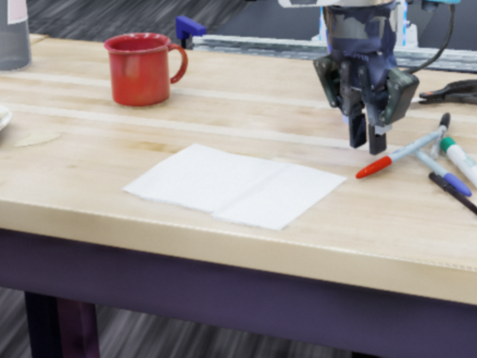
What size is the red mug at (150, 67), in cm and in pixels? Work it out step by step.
Physical span ~ 11.2 cm
Endpoints: (109, 74), (187, 61)
Span in the image = sqrt((187 - 109)**2 + (74 - 61)**2) = 79 px
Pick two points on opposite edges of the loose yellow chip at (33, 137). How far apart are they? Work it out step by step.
Physical span ~ 5.4 cm
Endpoints: (18, 140), (61, 132)
Span in the image = sqrt((61 - 18)**2 + (140 - 132)**2) = 44 px
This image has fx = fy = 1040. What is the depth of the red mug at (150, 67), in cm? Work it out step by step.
Depth = focal length * physical span / span in the image = 1040 * 11.2 / 79 = 147.4 cm
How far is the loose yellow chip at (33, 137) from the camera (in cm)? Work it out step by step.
Depth = focal length * physical span / span in the image = 1040 * 5.4 / 44 = 127.6 cm
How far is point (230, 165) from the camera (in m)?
1.198
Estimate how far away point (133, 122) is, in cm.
135.4
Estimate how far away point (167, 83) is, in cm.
142.0
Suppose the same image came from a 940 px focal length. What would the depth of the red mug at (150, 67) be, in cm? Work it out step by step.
Depth = focal length * physical span / span in the image = 940 * 11.2 / 79 = 133.3 cm
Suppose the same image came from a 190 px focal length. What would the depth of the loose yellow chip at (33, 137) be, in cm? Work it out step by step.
Depth = focal length * physical span / span in the image = 190 * 5.4 / 44 = 23.3 cm
